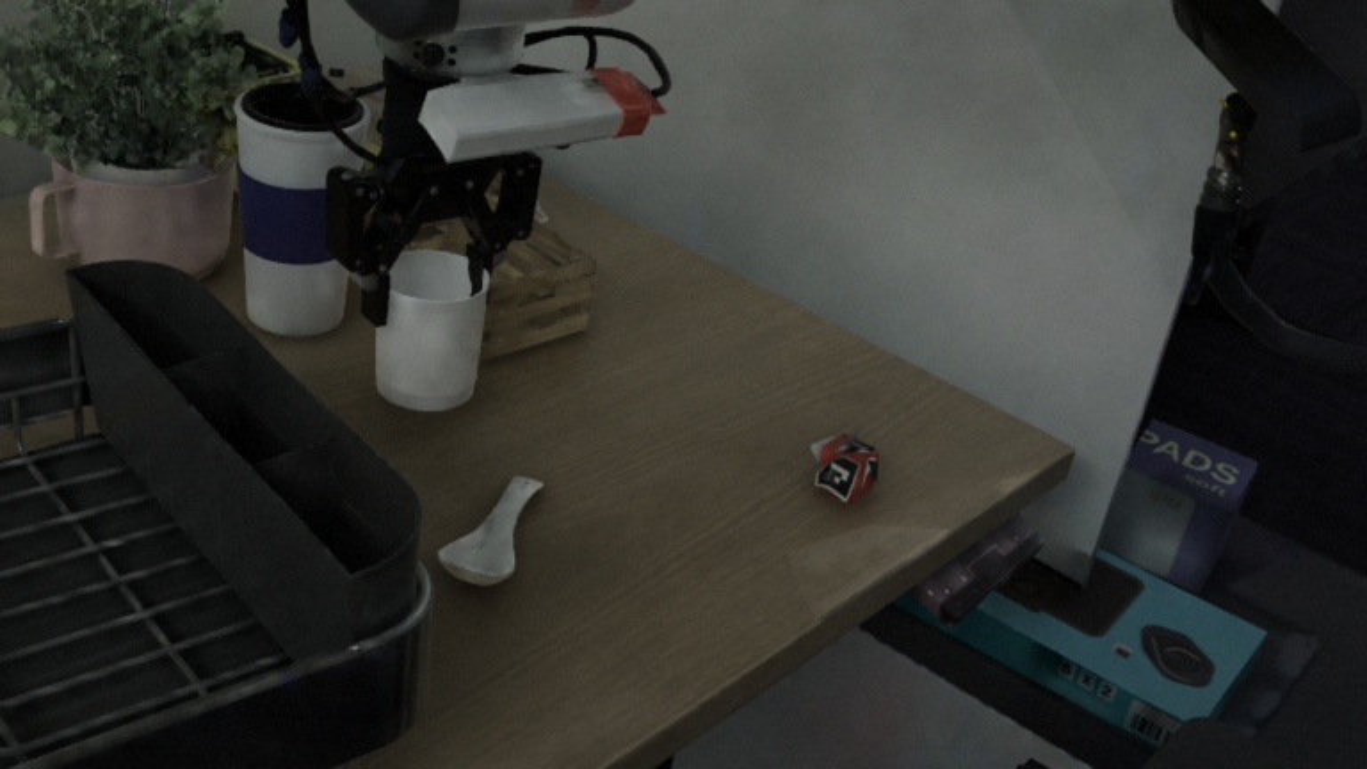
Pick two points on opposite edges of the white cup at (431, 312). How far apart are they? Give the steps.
Physical span ~ 10.7 cm
Edge pixels: (417, 410), (441, 251)
Span in the image = sqrt((441 - 417)**2 + (410 - 251)**2) = 161 px
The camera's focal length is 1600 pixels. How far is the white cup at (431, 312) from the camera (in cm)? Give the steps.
Depth = focal length * physical span / span in the image = 1600 * 10.7 / 161 = 106.3 cm
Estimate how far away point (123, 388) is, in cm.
84.1
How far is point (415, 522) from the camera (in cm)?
71.5
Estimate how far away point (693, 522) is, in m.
1.014
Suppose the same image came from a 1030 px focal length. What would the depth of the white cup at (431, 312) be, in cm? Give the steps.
Depth = focal length * physical span / span in the image = 1030 * 10.7 / 161 = 68.5 cm
